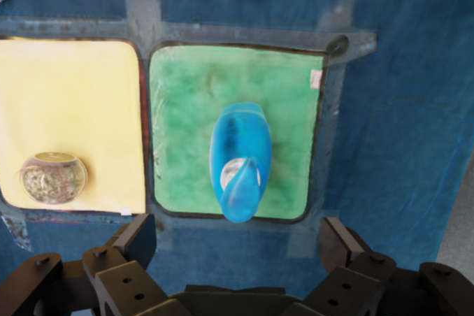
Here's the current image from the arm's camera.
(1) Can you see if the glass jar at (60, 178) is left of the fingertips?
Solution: Yes
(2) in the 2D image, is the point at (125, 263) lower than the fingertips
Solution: Yes
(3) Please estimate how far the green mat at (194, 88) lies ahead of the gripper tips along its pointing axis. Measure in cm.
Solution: 34.6 cm
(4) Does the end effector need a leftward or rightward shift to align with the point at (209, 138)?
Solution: Left
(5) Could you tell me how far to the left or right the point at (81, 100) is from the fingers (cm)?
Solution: Left 26.0 cm
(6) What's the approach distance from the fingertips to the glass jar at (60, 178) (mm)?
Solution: 272 mm
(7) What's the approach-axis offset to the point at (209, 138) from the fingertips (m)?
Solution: 0.346 m
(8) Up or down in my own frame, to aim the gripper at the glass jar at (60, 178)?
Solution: Down
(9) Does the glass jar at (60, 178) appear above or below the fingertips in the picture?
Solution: Above
